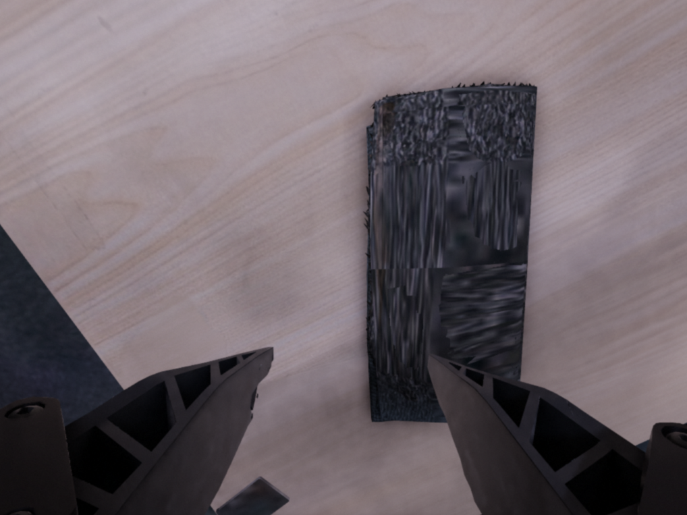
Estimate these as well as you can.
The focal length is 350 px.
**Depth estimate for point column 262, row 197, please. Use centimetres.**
About 16.1 centimetres from the camera.

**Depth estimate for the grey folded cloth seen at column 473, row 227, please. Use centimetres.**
About 15.4 centimetres from the camera.

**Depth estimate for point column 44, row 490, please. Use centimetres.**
About 3.9 centimetres from the camera.

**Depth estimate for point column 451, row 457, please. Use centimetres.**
About 19.3 centimetres from the camera.

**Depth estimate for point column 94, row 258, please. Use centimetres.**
About 16.6 centimetres from the camera.

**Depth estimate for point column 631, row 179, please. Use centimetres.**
About 16.4 centimetres from the camera.

